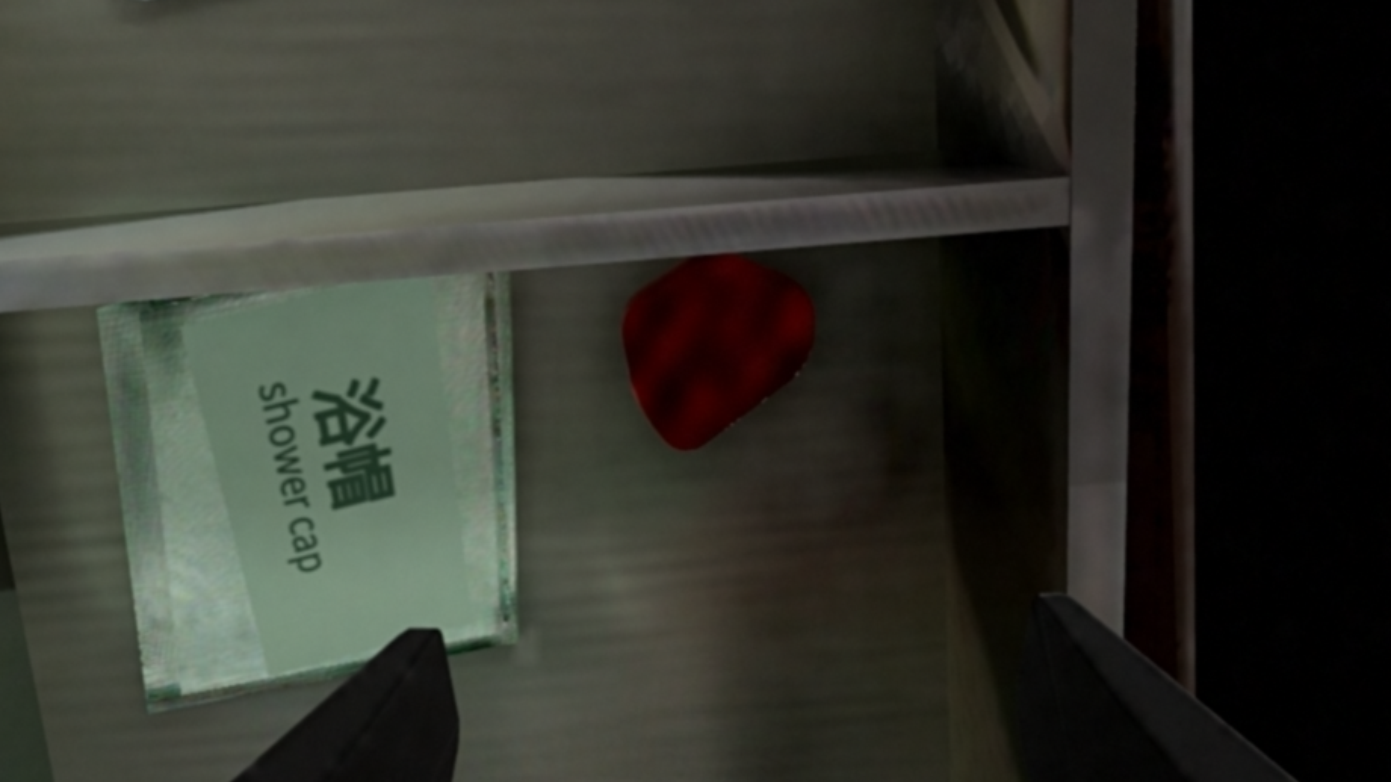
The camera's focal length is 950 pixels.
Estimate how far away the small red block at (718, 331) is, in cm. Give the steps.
Actual span ≈ 4.1 cm
Edges: (634, 394), (791, 278)
Span in the image = sqrt((791 - 634)^2 + (394 - 278)^2) = 195 px
Depth = focal length * actual span / span in the image = 950 * 4.1 / 195 = 20.0 cm
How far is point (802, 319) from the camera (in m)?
0.202
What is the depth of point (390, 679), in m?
0.072
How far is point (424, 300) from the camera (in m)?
0.201
